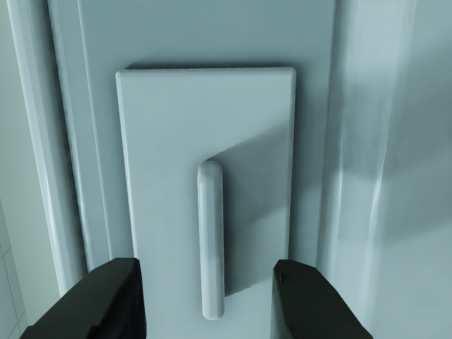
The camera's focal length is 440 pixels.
**Question:** Robot self-check: advance 1.3 centimeters in gripper direction; still short of the spot at pixel (41, 132)? Reply YES or NO.
**Answer:** YES

**Question:** you're the gripper. is the spot at pixel (392, 56) less than 20 centimeters from your fingertips? Reply YES or NO.
**Answer:** YES

**Question:** What's the sideways correction so the jaws line up with the spot at pixel (109, 155)? (Unit: cm)
**Answer:** 3.1 centimeters to the left

**Question:** Is the spot at pixel (109, 155) still farther away than 6 centimeters along the line the tool tip is pointing? Reply YES or NO.
**Answer:** NO

**Question:** For pointing straight at the spot at pixel (109, 155), is the needed shift up or down in the camera frame?
**Answer:** up

**Question:** Do you need to move left to be aligned with the spot at pixel (41, 132)? Reply YES or NO.
**Answer:** YES

